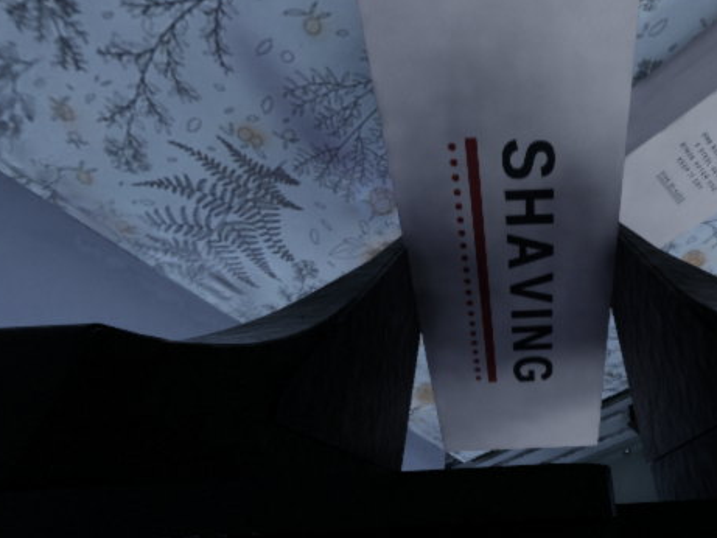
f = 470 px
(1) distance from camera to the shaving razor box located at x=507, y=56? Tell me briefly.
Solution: Its depth is about 9.0 cm.
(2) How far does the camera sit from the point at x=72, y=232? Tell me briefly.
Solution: The point at x=72, y=232 sits about 41.8 cm away.
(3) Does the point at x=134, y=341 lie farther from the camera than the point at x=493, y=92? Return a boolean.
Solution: False
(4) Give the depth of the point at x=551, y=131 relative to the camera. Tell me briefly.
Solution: The camera is 9.6 cm from the point at x=551, y=131.
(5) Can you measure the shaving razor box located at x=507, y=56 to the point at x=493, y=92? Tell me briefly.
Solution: Roughly 0.8 cm in a straight line.
